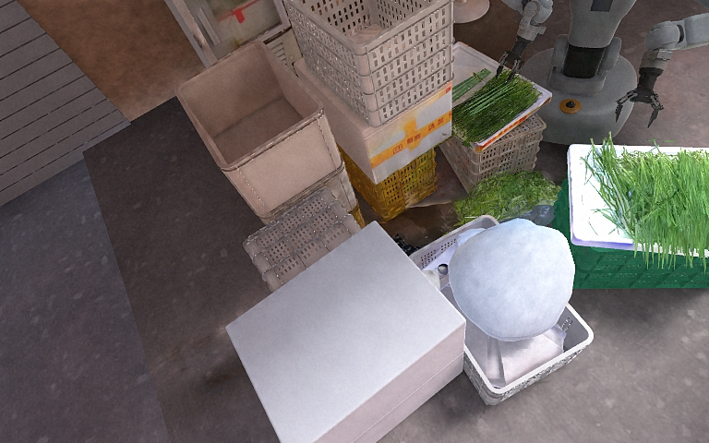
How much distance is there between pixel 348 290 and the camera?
1213 millimetres

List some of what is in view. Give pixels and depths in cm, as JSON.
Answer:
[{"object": "white box", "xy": [328, 360], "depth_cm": 111.5}, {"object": "white plastic crate", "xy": [581, 340], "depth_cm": 144.3}]

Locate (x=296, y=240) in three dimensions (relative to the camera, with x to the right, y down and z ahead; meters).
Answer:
(-0.216, 0.071, 1.483)

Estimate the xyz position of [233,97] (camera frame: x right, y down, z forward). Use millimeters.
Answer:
(-536, -548, 1752)

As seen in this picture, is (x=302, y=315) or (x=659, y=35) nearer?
(x=302, y=315)

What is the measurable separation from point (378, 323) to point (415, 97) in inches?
34.51

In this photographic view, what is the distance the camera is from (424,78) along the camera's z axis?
145.7 centimetres

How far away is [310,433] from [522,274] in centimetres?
82.2

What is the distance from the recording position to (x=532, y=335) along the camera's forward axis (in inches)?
53.13

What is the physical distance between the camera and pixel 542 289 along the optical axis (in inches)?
51.15

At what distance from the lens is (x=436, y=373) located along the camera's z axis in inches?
52.91

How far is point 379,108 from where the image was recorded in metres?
1.424

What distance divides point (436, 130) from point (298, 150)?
673mm

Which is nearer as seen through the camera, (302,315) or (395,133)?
(302,315)

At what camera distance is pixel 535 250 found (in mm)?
1337

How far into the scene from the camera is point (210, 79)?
1.645 metres

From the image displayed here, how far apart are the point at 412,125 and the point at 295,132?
539 millimetres

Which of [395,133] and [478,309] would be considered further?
[395,133]
